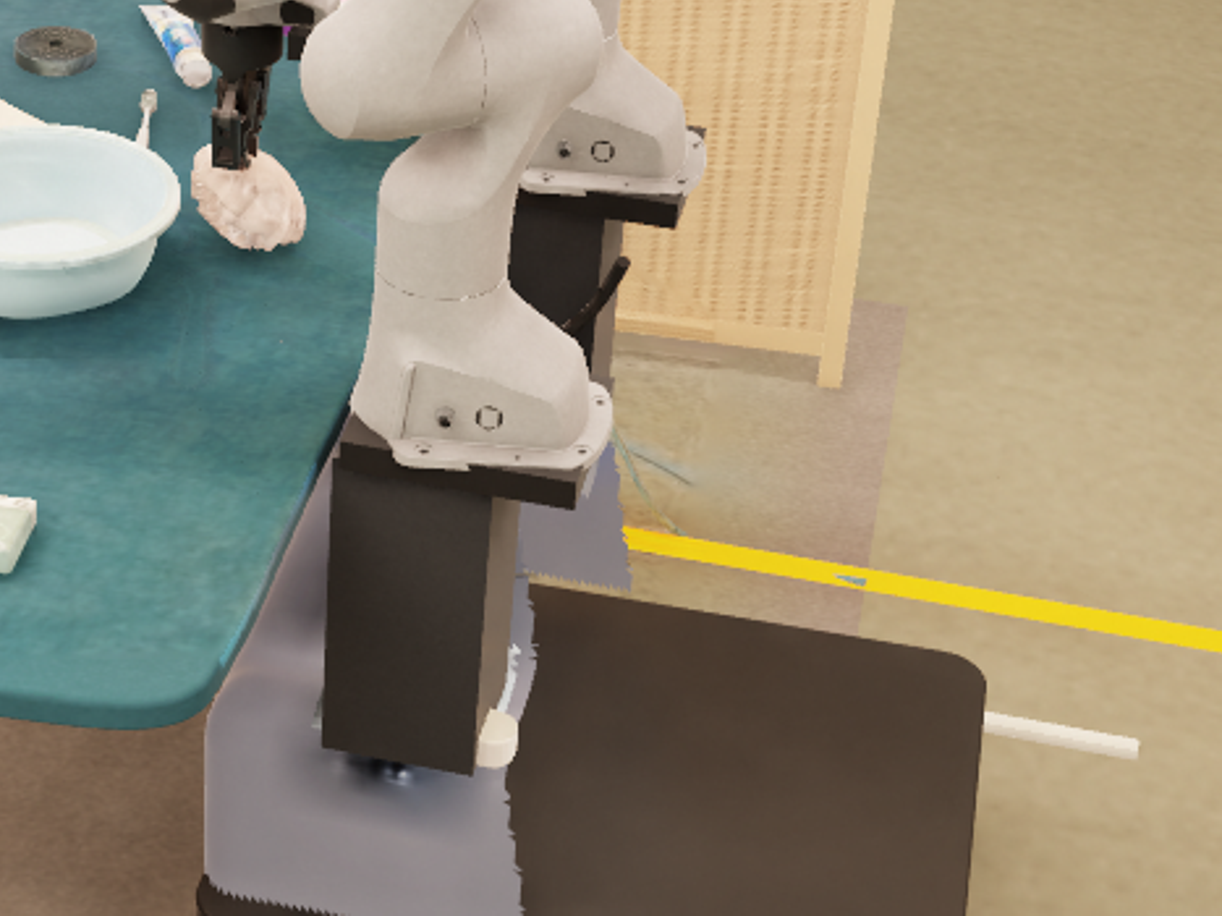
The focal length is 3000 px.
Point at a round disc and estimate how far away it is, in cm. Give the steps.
Position in the image: (43, 51)
Edge pixels: (16, 51), (96, 51)
Span in pixels = 96 − 16 = 80 px
True span ≈ 8.3 cm
Depth = focal length × true span / span in pixels = 3000 × 8.3 / 80 = 311.3 cm
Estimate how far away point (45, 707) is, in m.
2.248
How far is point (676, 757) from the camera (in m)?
3.092
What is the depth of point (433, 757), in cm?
267.6
